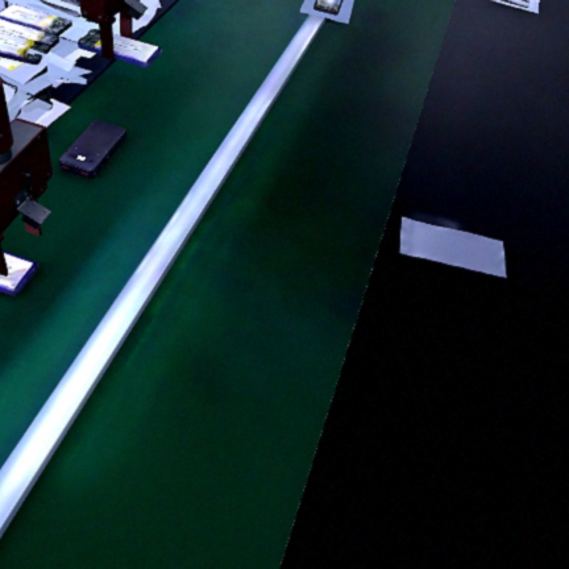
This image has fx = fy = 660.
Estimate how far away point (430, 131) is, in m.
1.398
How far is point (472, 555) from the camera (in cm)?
79.5
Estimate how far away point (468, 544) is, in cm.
80.3
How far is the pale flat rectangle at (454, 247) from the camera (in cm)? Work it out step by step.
True span ~ 18.6 cm
Opposite edges: (400, 234), (504, 259)
Span in the image = sqrt((504 - 400)**2 + (259 - 234)**2) = 107 px
Distance = focal length * true span / span in the image = 660 * 18.6 / 107 = 114.7 cm
